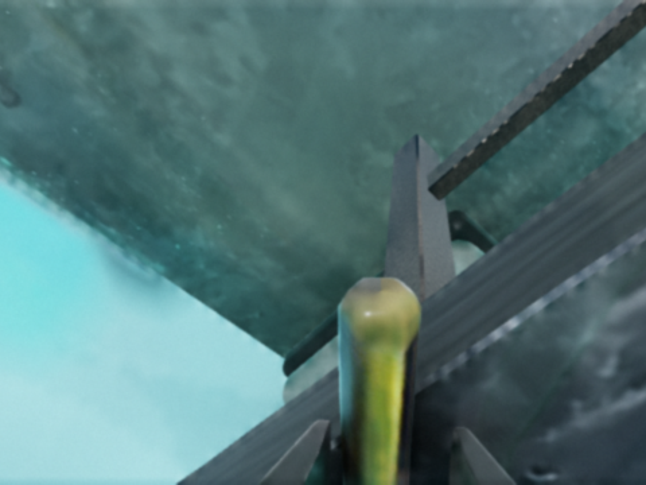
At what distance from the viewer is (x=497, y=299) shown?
101mm

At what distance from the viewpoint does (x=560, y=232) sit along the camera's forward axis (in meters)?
0.098

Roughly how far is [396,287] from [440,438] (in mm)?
46

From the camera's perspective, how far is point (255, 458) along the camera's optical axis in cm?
14.3

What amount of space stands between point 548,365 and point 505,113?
0.569 meters

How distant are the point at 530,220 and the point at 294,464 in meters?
0.071

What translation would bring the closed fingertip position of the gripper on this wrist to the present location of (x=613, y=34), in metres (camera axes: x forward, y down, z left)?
(0.412, -0.272, -0.301)

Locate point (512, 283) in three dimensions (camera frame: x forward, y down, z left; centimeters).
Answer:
(10.0, 0.8, -3.9)

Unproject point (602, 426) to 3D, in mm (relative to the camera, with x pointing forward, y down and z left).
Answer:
(102, 39, -59)

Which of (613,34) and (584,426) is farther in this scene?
(613,34)

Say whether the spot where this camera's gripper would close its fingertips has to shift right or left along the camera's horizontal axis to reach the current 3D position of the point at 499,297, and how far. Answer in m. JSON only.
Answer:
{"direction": "right", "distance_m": 0.022}

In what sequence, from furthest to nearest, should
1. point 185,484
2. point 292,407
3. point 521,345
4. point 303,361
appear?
1. point 303,361
2. point 185,484
3. point 292,407
4. point 521,345

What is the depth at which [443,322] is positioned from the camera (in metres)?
0.112

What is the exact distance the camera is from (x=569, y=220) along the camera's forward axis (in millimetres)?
98

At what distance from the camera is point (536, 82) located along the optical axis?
0.590 metres

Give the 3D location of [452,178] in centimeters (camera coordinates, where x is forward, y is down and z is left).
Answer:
(63.1, -8.2, -16.8)

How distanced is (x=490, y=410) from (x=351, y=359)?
1.53 inches

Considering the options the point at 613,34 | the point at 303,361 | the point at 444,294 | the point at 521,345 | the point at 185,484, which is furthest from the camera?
the point at 303,361

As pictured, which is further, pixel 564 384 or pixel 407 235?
pixel 407 235

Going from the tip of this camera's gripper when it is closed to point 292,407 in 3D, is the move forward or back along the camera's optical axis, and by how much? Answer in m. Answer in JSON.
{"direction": "forward", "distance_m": 0.037}

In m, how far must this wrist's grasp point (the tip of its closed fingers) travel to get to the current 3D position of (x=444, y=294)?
0.037

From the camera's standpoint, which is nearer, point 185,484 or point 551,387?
point 551,387

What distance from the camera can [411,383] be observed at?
91 millimetres

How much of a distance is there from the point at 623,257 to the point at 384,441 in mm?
54

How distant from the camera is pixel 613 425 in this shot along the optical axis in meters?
0.101

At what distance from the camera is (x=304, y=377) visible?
904 millimetres
